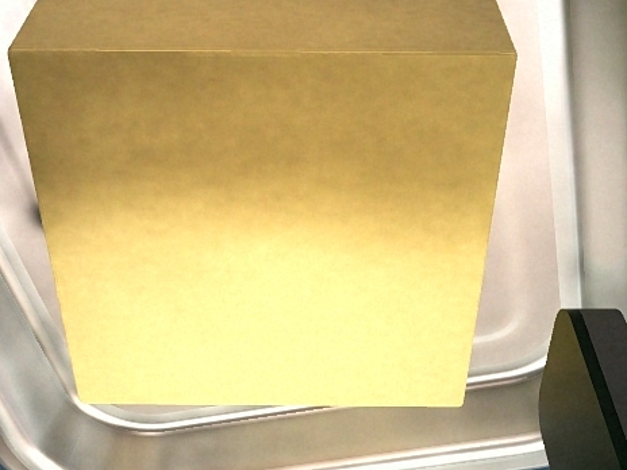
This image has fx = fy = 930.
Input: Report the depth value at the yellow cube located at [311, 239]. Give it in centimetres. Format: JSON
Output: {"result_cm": 14.3}
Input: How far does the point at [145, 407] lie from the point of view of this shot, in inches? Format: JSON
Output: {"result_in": 10.6}
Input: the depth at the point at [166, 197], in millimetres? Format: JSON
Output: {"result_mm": 138}
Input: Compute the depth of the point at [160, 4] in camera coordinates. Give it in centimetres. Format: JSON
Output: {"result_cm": 13.6}
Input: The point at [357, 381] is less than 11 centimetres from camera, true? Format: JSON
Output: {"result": false}
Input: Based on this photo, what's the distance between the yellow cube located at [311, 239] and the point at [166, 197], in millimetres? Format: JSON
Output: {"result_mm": 23}
